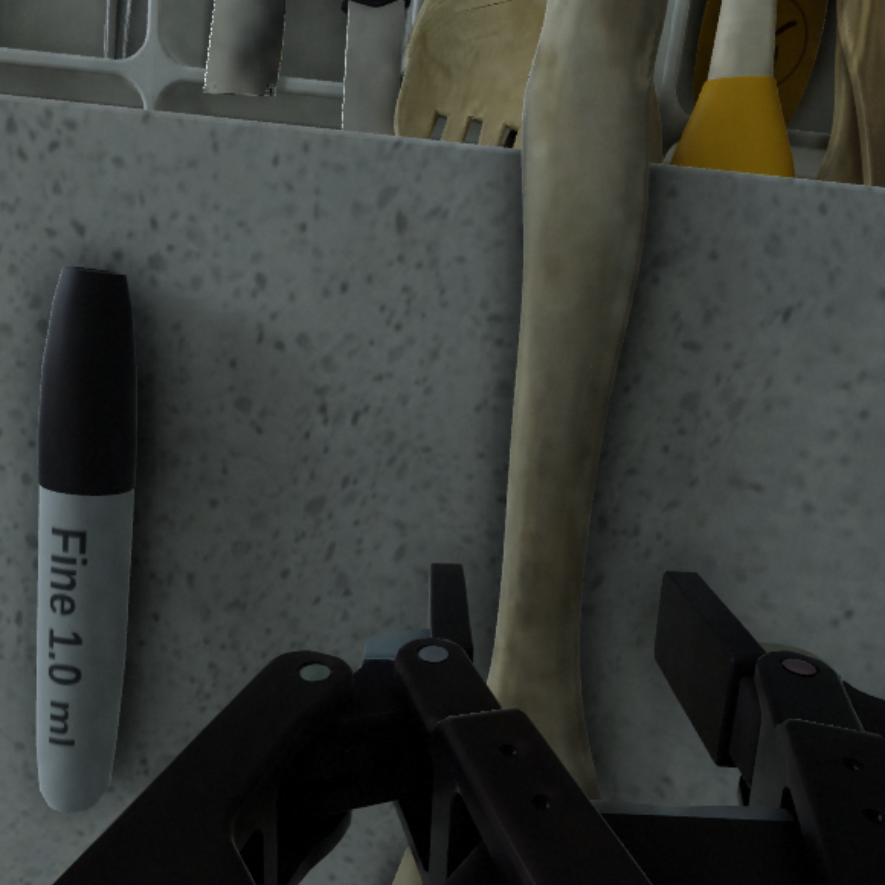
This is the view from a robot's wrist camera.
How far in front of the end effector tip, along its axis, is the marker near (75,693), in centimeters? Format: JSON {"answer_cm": 0.8}
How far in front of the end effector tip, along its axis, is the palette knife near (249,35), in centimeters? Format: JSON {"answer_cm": 14.2}
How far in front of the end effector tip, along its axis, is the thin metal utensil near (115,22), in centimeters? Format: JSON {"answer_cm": 17.7}
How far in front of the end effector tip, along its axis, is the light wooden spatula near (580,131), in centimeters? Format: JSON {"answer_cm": 2.0}
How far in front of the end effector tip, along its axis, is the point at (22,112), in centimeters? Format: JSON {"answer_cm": 3.0}
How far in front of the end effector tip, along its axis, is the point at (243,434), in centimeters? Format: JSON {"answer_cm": 2.8}
